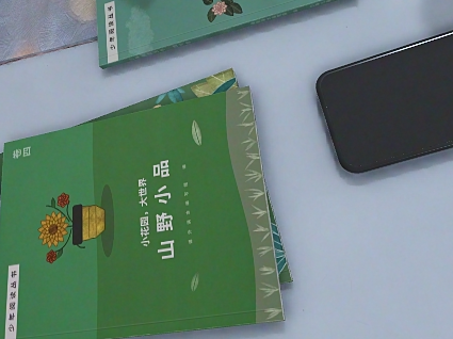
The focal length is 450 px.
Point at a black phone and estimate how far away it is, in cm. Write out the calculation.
Position in the image: (363, 95)
Edge pixels: (408, 44), (442, 152)
Apparent size = √((442 − 408)² + (152 − 44)²) = 113 px
Actual size ≈ 8.1 cm
Depth = focal length × actual size / apparent size = 450 × 8.1 / 113 = 32.3 cm
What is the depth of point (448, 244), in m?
0.288
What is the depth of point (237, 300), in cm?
30.3
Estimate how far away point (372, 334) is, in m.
0.284
